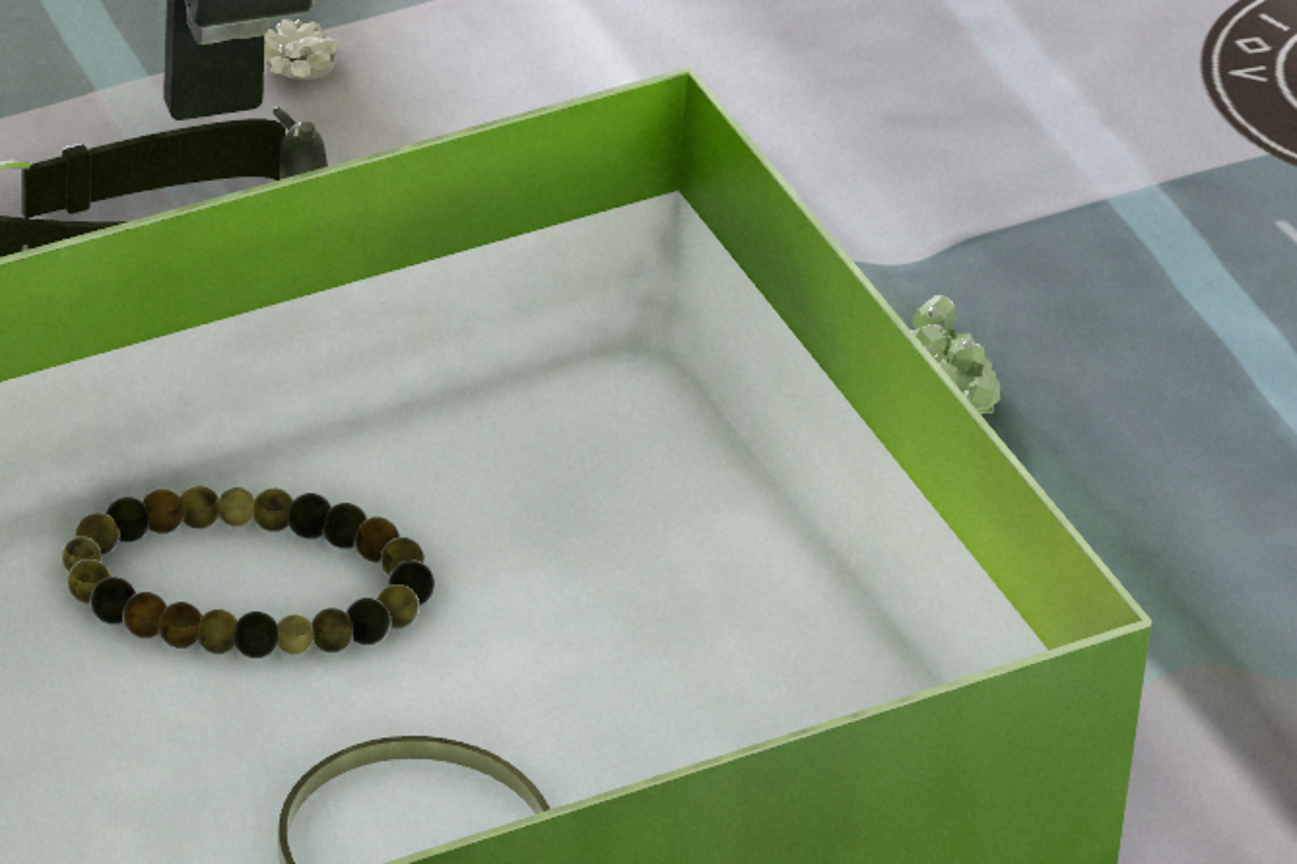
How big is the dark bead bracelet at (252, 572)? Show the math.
True span: about 8.2 cm
Opposite edges: (64, 567), (434, 577)
Span in the image = sqrt((434 - 64)^2 + (577 - 567)^2) = 370 px
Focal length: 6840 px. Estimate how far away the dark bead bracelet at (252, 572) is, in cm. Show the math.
Distance from the camera = focal length * true span / span in the image = 6840 * 8.2 / 370 = 151.6 cm
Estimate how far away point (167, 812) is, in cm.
147.0
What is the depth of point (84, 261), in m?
1.51
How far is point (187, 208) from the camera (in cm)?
151.1
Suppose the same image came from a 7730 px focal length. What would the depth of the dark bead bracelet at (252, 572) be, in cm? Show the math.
Distance from the camera = focal length * true span / span in the image = 7730 * 8.2 / 370 = 171.3 cm
